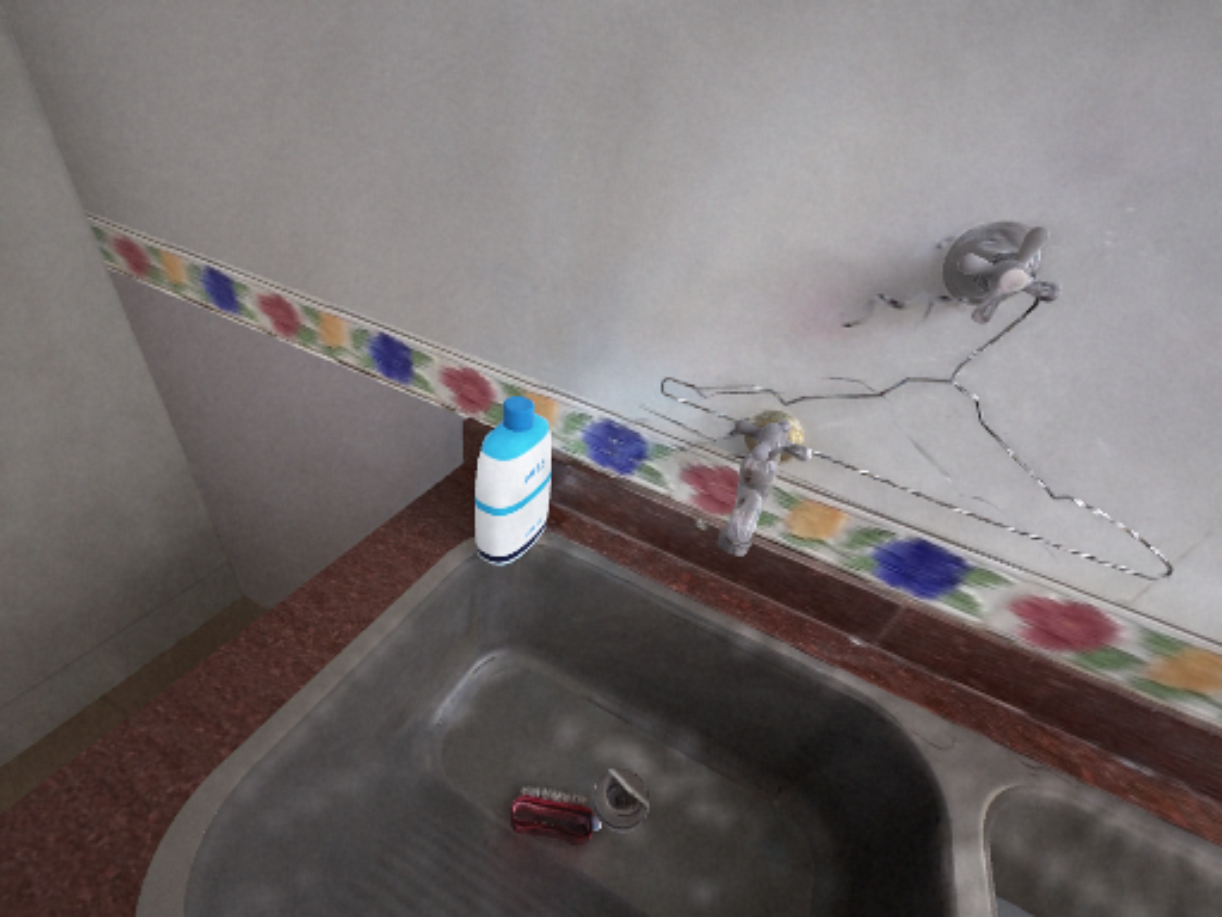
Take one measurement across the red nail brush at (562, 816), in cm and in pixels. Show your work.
True span ~ 10.3 cm
Endpoints: (510, 808), (598, 822)
Apparent span = sqrt((598 - 510)**2 + (822 - 808)**2) = 89 px
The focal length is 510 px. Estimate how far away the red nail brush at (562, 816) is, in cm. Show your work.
Distance = focal length * true span / apparent span = 510 * 10.3 / 89 = 59.0 cm
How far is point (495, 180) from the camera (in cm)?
53.0
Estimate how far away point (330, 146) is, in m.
0.597
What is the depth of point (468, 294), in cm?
61.3
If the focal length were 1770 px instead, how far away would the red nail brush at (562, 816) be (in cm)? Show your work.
Distance = focal length * true span / apparent span = 1770 * 10.3 / 89 = 204.8 cm
